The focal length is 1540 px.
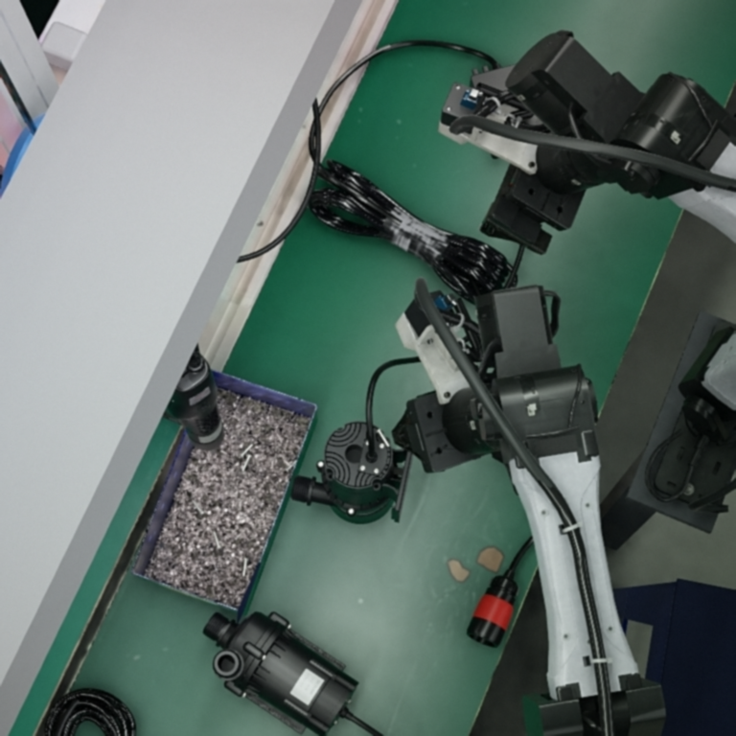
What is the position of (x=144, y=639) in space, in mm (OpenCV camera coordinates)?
(-231, 280, 1585)

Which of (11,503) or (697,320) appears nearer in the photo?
(11,503)

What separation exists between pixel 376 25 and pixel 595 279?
0.39 meters

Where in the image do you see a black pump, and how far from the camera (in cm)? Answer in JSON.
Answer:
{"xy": [264, 662], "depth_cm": 149.6}

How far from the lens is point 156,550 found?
159.3 centimetres

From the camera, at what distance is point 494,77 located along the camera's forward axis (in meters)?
1.72

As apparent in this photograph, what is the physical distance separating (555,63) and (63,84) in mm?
721

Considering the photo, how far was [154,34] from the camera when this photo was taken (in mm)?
507

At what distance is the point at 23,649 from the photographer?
1.514 ft

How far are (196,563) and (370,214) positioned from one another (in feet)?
1.36

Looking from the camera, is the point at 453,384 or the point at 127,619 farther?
the point at 127,619

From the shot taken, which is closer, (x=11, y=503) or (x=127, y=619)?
(x=11, y=503)

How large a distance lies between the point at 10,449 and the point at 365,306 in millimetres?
1213

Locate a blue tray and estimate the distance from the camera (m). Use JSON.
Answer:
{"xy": [172, 486], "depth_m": 1.595}

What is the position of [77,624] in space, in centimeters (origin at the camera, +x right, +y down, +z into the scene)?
(-29.4, 26.0, 155.6)

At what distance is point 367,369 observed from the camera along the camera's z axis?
5.438 feet

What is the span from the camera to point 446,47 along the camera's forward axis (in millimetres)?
1745

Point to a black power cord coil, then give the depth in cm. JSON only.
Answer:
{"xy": [98, 703], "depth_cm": 154.0}

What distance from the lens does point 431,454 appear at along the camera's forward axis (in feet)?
4.22

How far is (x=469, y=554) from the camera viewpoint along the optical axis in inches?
63.16
